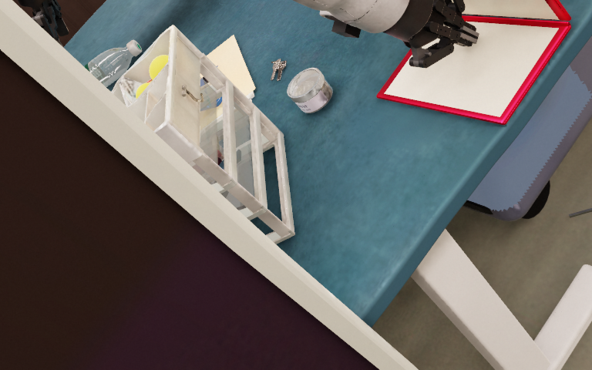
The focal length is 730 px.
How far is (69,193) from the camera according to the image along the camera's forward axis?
553 millimetres

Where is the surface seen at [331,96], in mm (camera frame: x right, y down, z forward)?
(54, -132, 1085)

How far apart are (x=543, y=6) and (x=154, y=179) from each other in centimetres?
54.6

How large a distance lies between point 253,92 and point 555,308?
2.499ft

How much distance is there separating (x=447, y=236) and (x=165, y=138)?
50.1cm

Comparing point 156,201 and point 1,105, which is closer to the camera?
point 1,105

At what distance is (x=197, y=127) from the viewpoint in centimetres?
87.1

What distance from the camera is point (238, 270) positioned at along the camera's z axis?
66.6 centimetres

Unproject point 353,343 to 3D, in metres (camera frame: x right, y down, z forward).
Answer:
(0.061, 0.167, 0.766)

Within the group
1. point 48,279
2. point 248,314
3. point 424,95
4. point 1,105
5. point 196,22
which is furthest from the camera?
point 196,22

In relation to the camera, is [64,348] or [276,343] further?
[276,343]

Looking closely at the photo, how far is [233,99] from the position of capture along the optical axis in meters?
0.996

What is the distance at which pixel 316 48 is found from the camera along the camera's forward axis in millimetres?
1191

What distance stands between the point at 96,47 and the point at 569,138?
43.82 inches

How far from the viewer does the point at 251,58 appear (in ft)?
4.241

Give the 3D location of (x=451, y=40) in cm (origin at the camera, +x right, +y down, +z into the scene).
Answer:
(19.9, -18.5, 92.9)

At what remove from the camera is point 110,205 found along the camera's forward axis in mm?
575

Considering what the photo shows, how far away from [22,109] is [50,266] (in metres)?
0.125

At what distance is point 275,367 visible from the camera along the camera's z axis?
723 mm

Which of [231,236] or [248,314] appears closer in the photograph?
[231,236]

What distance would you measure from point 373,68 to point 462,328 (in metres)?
0.486

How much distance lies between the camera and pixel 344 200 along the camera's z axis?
0.932 m

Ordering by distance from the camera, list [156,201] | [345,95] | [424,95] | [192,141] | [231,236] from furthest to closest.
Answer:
[345,95] > [424,95] > [192,141] > [231,236] > [156,201]
